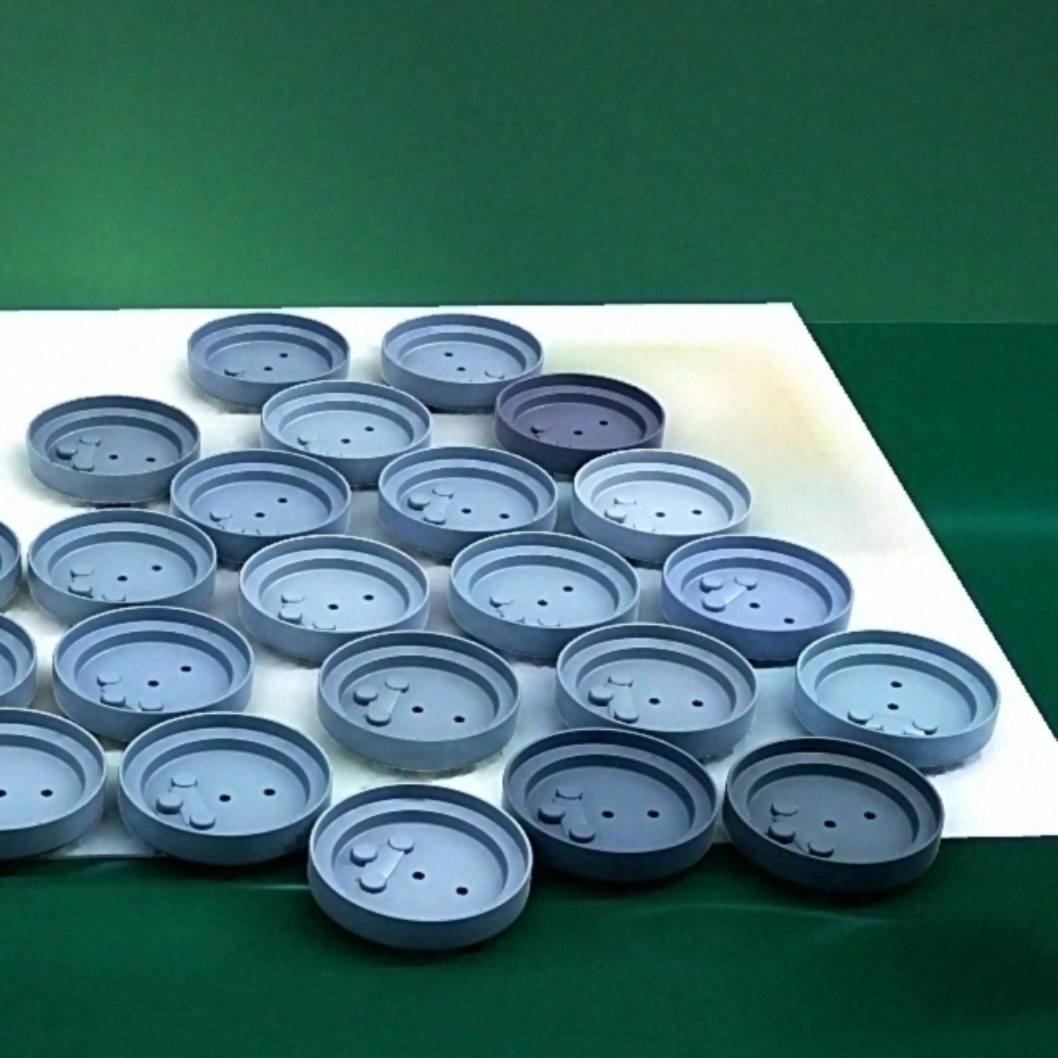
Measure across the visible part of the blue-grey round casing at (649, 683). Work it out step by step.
True span ~ 6.5 cm
Edge pixels: (556, 660), (755, 709)
Span in pixels = sqrt((755 - 556)**2 + (709 - 660)**2) = 205 px
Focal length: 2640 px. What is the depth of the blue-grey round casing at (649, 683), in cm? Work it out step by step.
Distance from the camera = focal length * true span / span in pixels = 2640 * 6.5 / 205 = 83.7 cm
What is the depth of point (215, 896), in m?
0.76
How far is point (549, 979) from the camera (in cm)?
73.0
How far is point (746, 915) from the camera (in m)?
0.76
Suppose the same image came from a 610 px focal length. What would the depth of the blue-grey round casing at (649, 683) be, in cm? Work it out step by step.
Distance from the camera = focal length * true span / span in pixels = 610 * 6.5 / 205 = 19.3 cm
